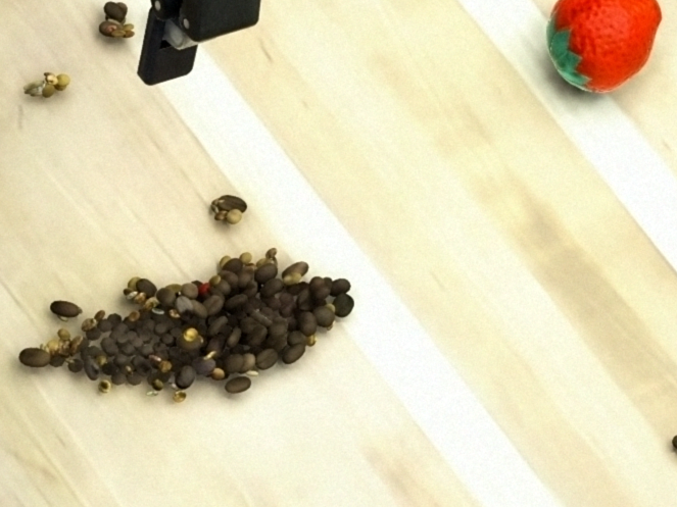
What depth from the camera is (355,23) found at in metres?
1.748

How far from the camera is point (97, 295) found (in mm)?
1676

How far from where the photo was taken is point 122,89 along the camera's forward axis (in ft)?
5.642

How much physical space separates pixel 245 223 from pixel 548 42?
149 millimetres

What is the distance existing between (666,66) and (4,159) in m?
0.283

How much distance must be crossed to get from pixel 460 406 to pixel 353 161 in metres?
0.117

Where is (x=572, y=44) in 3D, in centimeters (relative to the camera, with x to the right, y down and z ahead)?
(9.6, -8.6, 171.6)

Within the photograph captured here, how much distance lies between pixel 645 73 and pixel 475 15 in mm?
76

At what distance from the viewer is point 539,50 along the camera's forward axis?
1754 mm

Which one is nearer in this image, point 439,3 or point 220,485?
point 220,485

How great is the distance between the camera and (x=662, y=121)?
174.6 centimetres

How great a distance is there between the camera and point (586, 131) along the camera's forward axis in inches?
68.48

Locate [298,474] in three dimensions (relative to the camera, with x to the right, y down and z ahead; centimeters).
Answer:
(-1.6, 8.8, 165.2)

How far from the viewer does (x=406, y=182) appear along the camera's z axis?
1.718m

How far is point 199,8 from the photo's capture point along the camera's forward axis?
1.517 m
